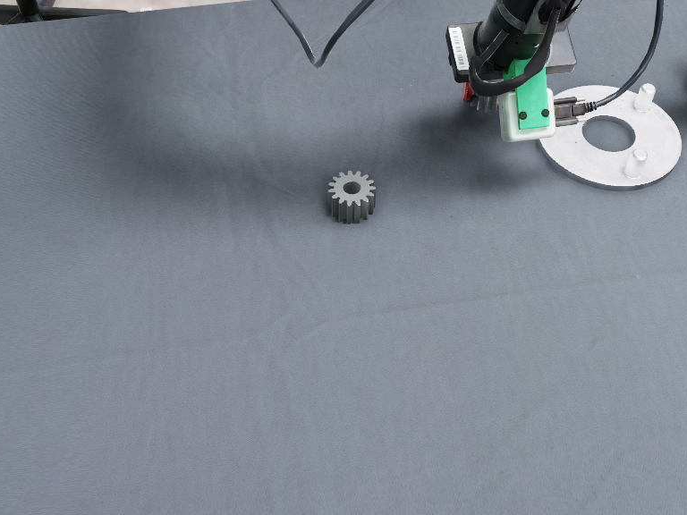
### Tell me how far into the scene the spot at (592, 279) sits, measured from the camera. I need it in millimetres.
714

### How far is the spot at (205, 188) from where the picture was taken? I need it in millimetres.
775

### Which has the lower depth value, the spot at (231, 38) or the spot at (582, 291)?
spot at (582, 291)

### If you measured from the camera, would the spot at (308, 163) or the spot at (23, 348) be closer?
spot at (23, 348)

